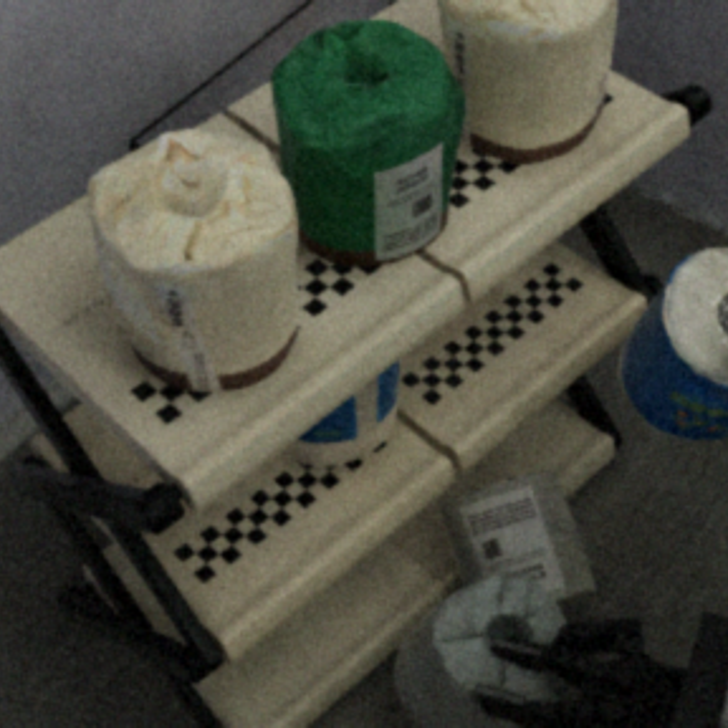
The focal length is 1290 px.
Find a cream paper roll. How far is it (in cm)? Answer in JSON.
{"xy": [221, 256], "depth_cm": 71.6}
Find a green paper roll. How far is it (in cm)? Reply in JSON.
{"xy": [372, 157], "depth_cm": 77.7}
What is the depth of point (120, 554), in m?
1.201
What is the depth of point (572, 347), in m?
1.056
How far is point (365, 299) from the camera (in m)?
0.837
